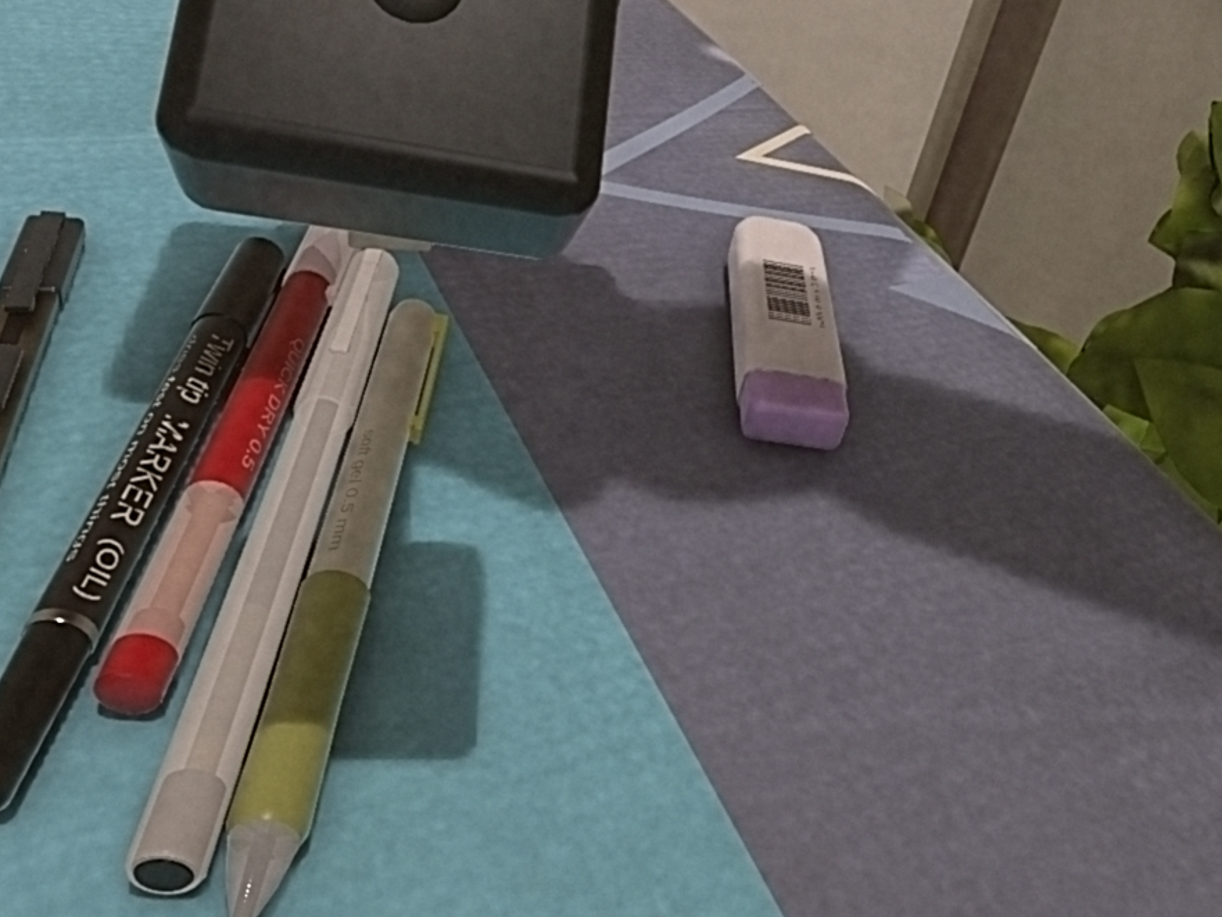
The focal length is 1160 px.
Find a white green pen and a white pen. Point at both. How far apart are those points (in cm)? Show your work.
White green pen: at (269, 773), depth ~ 16.3 cm
White pen: at (228, 669), depth ~ 17.6 cm
Offset across the image ~ 1.6 cm
Depth offset = 17.6 - 16.3 = 1.3 cm
Distance = sqrt(offset across the image**2 + depth offset**2) = sqrt(1.6**2 + 1.3**2) = 2.1 cm
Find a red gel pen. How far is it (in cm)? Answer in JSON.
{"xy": [225, 487], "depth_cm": 20.7}
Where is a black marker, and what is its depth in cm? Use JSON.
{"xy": [160, 446], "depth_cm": 21.0}
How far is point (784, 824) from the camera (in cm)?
19.0
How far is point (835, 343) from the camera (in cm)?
28.6
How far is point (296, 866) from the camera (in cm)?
16.5
